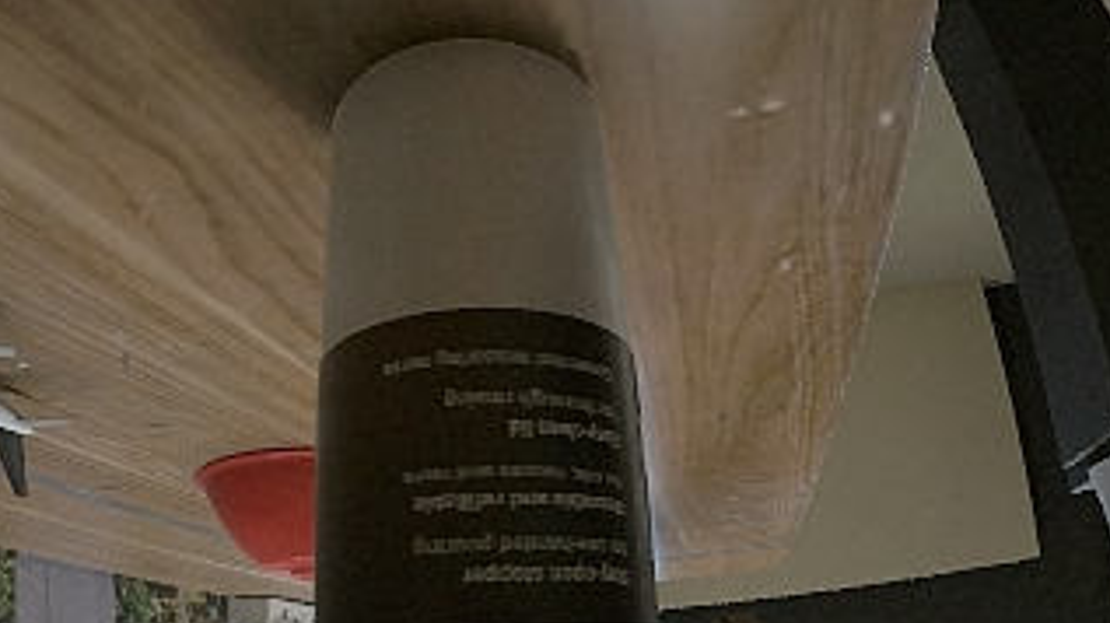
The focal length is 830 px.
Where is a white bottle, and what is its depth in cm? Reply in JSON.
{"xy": [467, 351], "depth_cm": 12.9}
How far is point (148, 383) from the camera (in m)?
0.332
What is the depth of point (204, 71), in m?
0.161
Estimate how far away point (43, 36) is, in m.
0.145
